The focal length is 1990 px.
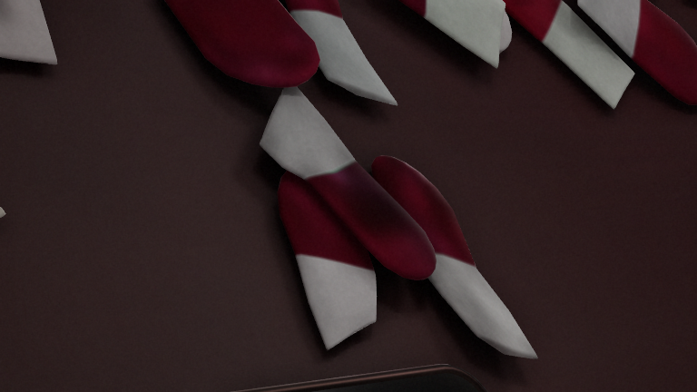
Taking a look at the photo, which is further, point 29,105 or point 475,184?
point 475,184

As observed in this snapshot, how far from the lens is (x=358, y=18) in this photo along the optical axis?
48.0 centimetres

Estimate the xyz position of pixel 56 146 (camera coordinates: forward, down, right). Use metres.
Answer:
(0.388, -0.010, -0.057)

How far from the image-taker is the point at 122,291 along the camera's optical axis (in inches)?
14.79

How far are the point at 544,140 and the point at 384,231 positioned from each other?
9.1cm

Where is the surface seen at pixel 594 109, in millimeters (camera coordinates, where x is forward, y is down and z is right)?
(524, -23, 65)

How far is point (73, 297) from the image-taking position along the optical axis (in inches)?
14.44

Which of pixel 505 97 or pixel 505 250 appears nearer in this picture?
pixel 505 250

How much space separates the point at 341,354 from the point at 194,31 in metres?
0.079

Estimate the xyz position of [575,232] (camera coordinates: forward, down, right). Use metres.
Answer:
(0.484, 0.009, 0.055)

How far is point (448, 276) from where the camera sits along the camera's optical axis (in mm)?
434

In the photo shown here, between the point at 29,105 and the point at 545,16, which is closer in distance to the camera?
the point at 29,105

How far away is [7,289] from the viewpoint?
1.174 feet

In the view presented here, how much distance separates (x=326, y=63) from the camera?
45.2 cm

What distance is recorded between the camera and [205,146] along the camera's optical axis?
41.6cm

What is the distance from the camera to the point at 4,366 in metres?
0.347

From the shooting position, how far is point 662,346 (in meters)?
0.479

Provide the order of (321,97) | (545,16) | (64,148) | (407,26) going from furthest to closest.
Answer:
(545,16)
(407,26)
(321,97)
(64,148)

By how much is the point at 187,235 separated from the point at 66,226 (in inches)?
1.14

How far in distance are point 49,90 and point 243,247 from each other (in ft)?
0.165

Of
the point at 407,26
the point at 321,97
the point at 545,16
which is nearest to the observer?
the point at 321,97

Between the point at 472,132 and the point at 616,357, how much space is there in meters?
0.065
